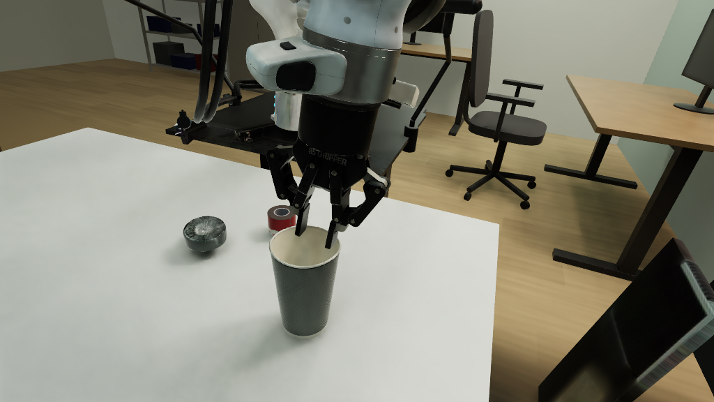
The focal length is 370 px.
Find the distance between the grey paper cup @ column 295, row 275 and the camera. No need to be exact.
43 centimeters or so.
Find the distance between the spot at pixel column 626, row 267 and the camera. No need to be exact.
182 centimeters or so.
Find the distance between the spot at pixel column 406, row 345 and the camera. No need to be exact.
50 centimeters or so.
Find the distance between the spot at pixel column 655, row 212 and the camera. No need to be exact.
166 centimeters or so.
